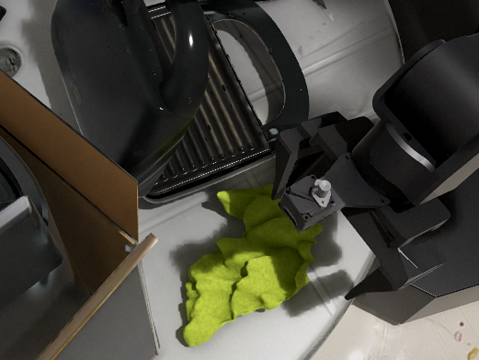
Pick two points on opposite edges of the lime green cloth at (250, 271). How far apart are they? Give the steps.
Real size ≈ 9.1 cm
Endpoints: (205, 255), (299, 290)
Size in the image = √((299 − 205)² + (290 − 255)²) = 100 px
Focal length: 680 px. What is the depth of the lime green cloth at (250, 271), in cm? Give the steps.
Distance from the camera = focal length × real size ÷ size in the image = 680 × 9.1 ÷ 100 = 61.9 cm
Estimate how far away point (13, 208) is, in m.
0.304
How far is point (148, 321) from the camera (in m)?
0.515
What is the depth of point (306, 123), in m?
0.544
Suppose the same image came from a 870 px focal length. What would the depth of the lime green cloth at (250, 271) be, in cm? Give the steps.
Distance from the camera = focal length × real size ÷ size in the image = 870 × 9.1 ÷ 100 = 79.2 cm
